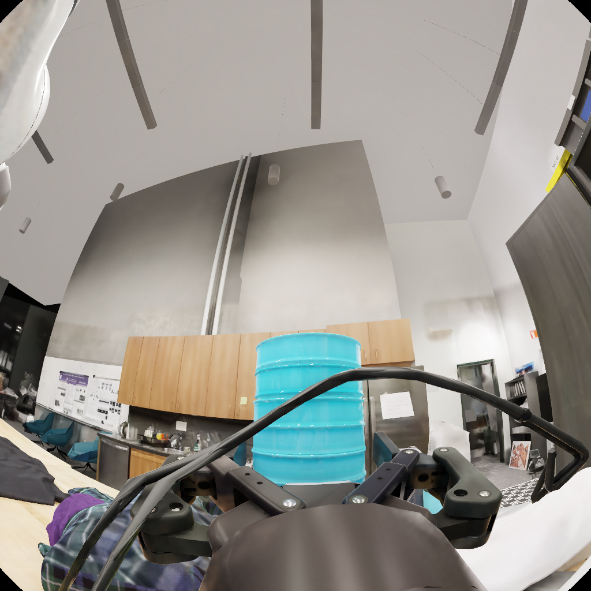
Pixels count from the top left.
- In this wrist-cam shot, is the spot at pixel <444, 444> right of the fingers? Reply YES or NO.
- YES
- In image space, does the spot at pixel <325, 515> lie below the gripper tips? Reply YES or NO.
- YES
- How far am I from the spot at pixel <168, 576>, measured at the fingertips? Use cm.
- 26.2 cm
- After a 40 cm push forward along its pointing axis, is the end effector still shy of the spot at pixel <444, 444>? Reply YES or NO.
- NO
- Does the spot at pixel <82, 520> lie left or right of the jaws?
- Left
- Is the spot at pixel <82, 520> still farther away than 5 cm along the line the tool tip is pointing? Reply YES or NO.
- NO
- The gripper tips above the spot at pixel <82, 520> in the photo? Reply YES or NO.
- YES
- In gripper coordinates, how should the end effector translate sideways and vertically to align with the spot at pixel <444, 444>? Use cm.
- 28.1 cm right, 15.5 cm down
